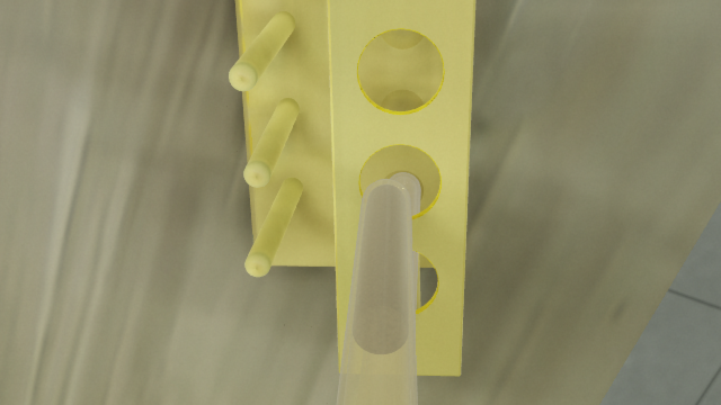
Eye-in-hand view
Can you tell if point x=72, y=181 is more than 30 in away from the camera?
No
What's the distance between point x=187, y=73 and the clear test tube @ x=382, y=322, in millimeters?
187 mm
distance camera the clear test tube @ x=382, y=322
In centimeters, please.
14.2 cm
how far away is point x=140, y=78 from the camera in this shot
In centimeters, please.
30.2 cm
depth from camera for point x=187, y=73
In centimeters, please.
30.0 cm
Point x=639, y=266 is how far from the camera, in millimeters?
321 mm
